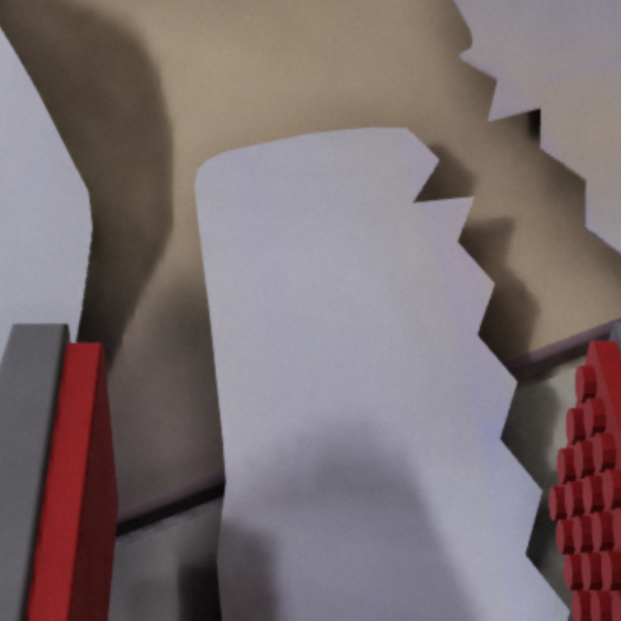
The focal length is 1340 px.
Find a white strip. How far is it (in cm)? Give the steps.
Position in the image: (322, 465)
Edges: (217, 389), (508, 371)
Apparent size = √((508 - 217)² + (389 - 371)²) = 292 px
Physical size ≈ 3.2 cm
Depth = focal length × physical size / apparent size = 1340 × 3.2 / 292 = 14.7 cm
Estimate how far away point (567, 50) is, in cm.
18.0
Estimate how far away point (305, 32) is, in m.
0.193
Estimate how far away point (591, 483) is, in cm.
11.0
